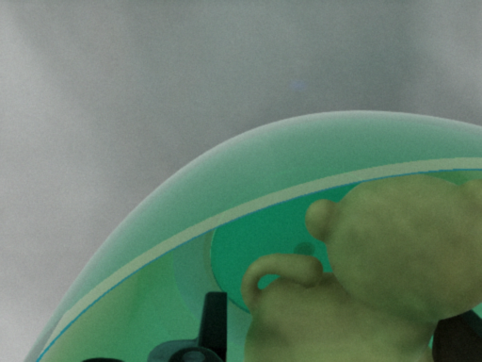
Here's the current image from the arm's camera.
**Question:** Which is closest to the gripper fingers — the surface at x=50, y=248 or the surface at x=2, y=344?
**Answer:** the surface at x=50, y=248

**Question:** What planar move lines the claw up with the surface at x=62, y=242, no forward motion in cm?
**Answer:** 8.6 centimetres left, 2.3 centimetres up

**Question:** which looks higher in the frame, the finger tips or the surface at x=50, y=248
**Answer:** the surface at x=50, y=248

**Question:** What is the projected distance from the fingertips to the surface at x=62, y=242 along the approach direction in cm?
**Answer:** about 0.5 centimetres

